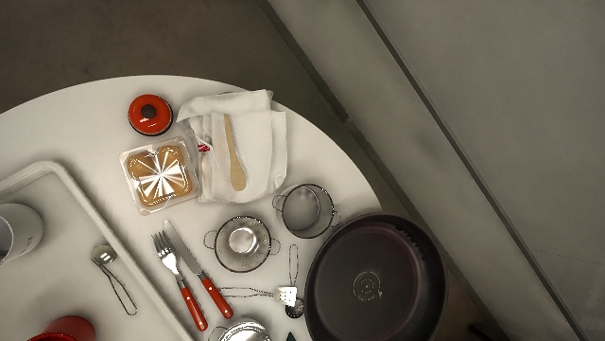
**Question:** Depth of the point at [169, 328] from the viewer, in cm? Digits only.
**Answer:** 59.3

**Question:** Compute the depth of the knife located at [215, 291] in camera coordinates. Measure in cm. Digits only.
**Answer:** 61.3

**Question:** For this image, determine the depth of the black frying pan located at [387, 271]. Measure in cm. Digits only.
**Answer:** 72.4

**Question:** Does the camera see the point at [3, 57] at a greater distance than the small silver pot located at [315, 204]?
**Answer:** yes

